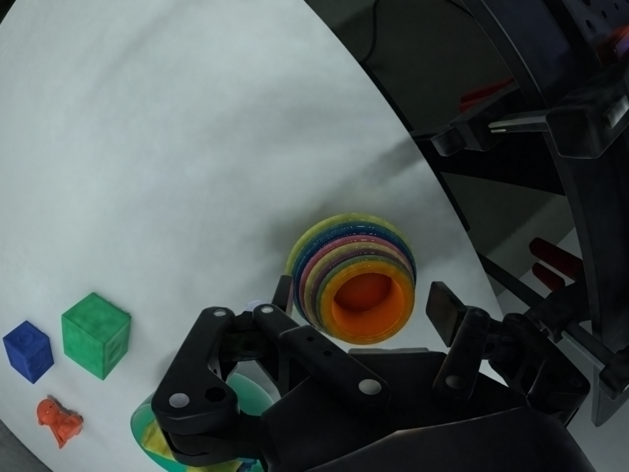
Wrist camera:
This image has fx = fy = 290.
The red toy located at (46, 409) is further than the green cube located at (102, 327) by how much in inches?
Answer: About 2.3 in.
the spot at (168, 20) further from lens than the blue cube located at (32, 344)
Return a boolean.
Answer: false
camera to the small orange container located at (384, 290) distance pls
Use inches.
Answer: Roughly 7.0 in.
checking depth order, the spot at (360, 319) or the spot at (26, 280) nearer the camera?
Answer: The spot at (360, 319) is in front.
